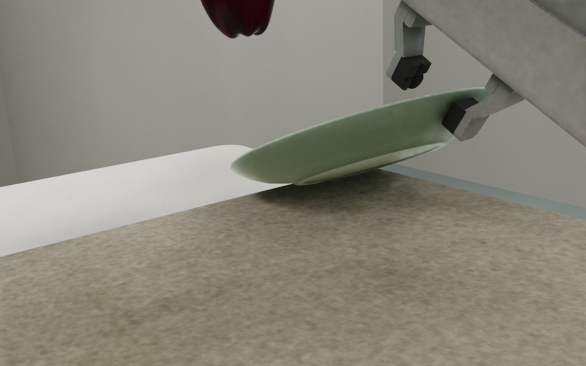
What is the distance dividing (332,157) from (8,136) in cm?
179.7

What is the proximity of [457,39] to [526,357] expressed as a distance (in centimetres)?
16.8

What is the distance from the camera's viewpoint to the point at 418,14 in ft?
1.15

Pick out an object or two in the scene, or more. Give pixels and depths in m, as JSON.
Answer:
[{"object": "green plate", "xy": [392, 134], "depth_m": 0.351}]

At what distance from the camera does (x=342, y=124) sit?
1.109 ft

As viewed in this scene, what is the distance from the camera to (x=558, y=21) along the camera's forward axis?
0.933ft

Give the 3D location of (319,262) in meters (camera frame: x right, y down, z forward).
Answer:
(0.013, 0.039, 0.314)

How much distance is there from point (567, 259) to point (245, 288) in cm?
15.4

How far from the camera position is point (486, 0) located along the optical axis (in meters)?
0.31

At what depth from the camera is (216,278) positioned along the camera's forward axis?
0.30 m

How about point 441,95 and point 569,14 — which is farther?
point 441,95

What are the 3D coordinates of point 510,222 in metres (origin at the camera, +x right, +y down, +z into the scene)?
(0.122, 0.022, 0.358)

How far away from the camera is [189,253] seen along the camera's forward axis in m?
0.33

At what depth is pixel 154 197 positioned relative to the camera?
617mm

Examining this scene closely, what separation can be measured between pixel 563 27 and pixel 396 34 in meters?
0.10

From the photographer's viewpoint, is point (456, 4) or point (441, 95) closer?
point (456, 4)

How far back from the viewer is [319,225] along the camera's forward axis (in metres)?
0.36

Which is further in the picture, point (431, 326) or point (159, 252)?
point (159, 252)
